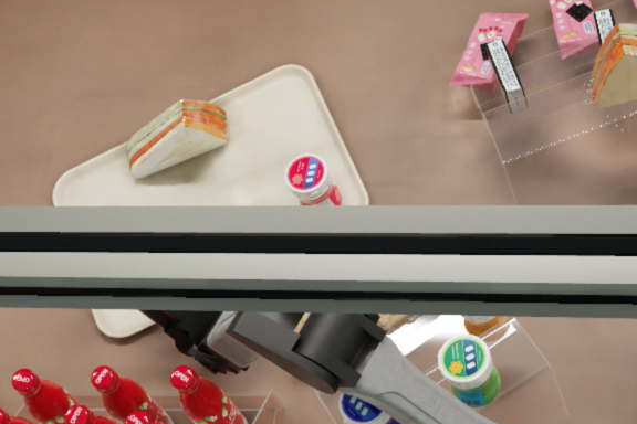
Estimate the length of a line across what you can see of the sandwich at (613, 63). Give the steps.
Real size ≈ 11.7 cm
Endpoints: (602, 122), (622, 23)
Size in pixels = sqrt((622 - 602)^2 + (122 - 23)^2) = 101 px
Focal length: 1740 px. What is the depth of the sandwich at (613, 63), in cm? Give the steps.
Depth = focal length * real size / size in pixels = 1740 * 11.7 / 101 = 201.6 cm
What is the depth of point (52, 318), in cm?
223.9
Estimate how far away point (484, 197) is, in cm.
214.2
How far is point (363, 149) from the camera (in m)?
2.216
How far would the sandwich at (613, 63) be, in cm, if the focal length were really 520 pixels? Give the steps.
Depth = focal length * real size / size in pixels = 520 * 11.7 / 101 = 60.2 cm
